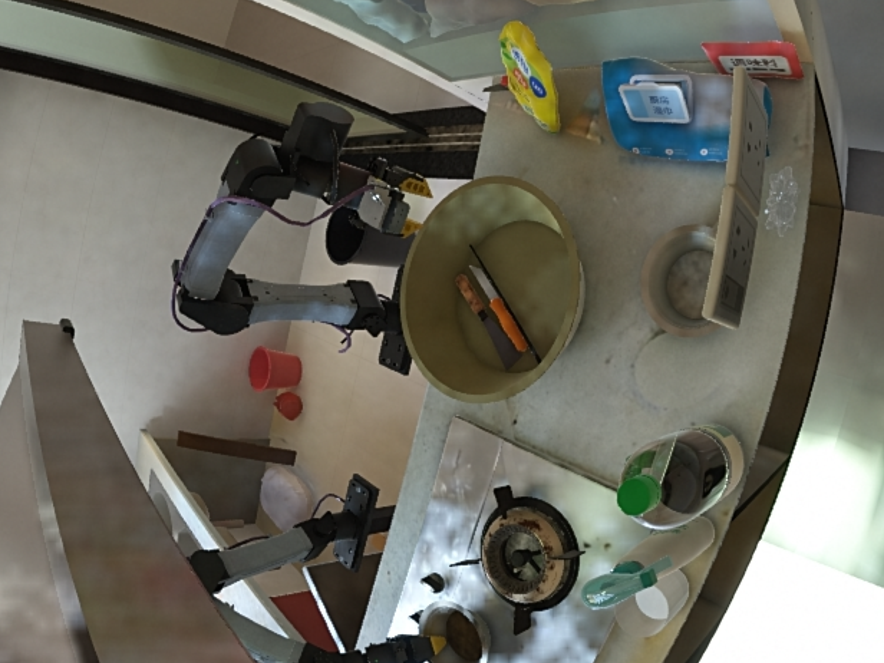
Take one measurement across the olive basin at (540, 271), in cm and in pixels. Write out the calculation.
Actual span ≈ 34.3 cm
Edges: (492, 176), (492, 403)
Span in pixels = 403 − 176 = 227 px
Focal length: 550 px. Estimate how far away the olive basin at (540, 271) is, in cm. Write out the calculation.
Depth = focal length × actual span ÷ span in pixels = 550 × 34.3 ÷ 227 = 83.1 cm
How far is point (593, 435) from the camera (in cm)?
72.9
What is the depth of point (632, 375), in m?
0.694
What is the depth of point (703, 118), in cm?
59.9
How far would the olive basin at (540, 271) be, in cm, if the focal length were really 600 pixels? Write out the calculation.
Depth = focal length × actual span ÷ span in pixels = 600 × 34.3 ÷ 227 = 90.7 cm
